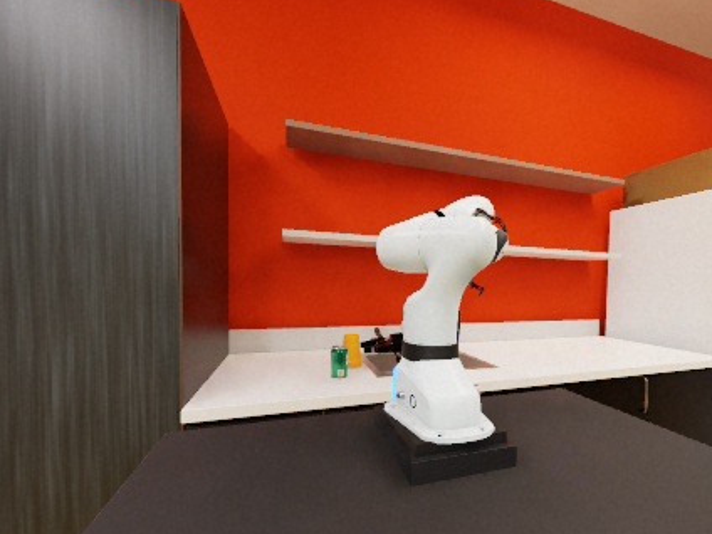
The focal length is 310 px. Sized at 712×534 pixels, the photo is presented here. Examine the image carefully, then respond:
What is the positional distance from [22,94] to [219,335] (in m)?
0.773

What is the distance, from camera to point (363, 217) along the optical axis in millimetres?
1536

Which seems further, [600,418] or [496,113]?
[496,113]

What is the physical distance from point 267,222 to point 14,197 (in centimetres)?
76.7

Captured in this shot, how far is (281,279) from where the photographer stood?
1.449 meters

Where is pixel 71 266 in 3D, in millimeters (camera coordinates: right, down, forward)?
(-617, 9, 778)

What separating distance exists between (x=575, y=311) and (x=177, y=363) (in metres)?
2.039

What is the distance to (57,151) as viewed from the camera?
0.790 meters

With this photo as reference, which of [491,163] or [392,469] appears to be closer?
[392,469]

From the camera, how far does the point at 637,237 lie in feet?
5.228

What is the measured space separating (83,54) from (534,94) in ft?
6.421

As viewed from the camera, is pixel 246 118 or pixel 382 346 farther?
pixel 246 118

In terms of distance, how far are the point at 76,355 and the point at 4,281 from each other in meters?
0.203

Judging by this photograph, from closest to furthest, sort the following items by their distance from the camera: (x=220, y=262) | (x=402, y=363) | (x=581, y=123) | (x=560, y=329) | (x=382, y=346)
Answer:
1. (x=402, y=363)
2. (x=382, y=346)
3. (x=220, y=262)
4. (x=560, y=329)
5. (x=581, y=123)

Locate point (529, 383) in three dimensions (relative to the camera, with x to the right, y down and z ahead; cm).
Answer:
(60.5, 40.5, 96.1)

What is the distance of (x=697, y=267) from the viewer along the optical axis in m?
1.307

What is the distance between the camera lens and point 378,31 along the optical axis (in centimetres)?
160.0

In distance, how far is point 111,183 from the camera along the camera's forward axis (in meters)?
0.804

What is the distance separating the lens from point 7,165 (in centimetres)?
77.2

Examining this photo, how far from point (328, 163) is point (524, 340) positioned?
140.5cm

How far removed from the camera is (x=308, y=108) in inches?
59.69

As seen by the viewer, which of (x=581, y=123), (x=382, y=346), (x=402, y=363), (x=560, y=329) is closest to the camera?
(x=402, y=363)

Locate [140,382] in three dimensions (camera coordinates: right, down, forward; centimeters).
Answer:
(-49.8, 28.3, 78.5)
